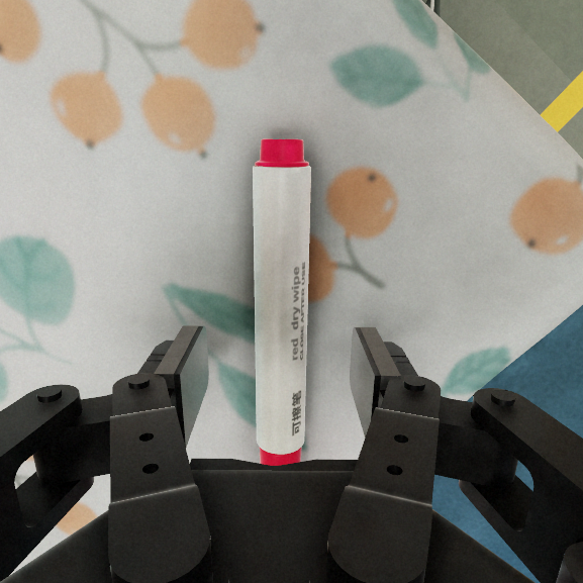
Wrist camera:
[request] What's the depth to the red capped marker at (286, 291)? Use a full sentence.
[reply] In this image, the depth of the red capped marker at (286, 291) is roughly 14 cm.
[request] What's the distance to the spot at (407, 130) from the camera position? Use a full sentence.
[reply] The spot at (407, 130) sits 15 cm from the camera.
[request] Judge whether the spot at (313, 229) lies more than 36 cm away from the camera.
[reply] No.
[request] Camera-wise, the spot at (446, 503) or the spot at (335, 230), which is closer? Use a full sentence.
[reply] The nearer to the camera, of the spot at (446, 503) and the spot at (335, 230), is the spot at (335, 230).
